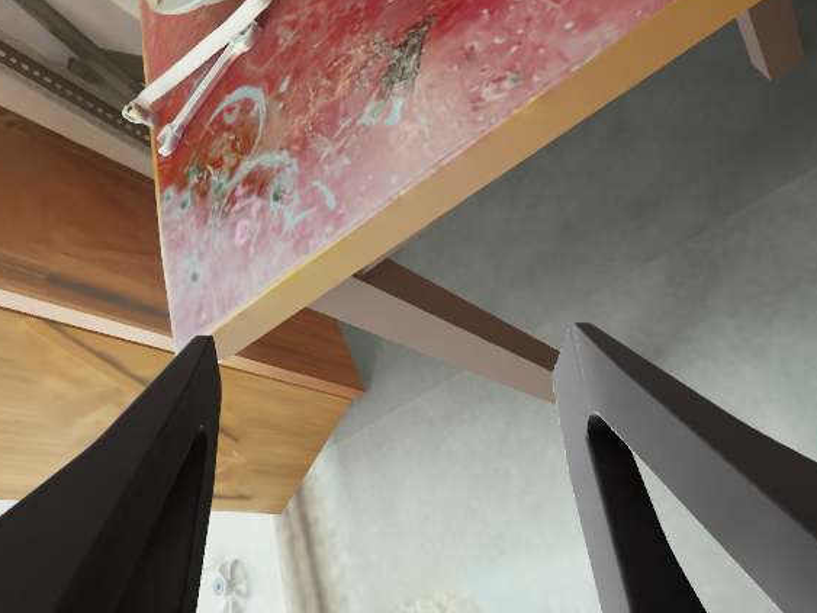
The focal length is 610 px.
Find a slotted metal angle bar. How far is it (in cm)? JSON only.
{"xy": [83, 89], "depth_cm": 121.1}
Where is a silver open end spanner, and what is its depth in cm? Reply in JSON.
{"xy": [209, 82], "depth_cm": 51.0}
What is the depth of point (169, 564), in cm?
8.7
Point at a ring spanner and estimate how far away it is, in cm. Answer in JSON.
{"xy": [202, 54], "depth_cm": 52.8}
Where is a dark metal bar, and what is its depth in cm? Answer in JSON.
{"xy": [92, 57], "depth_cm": 114.8}
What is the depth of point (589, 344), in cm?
9.2
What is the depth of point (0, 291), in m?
0.810
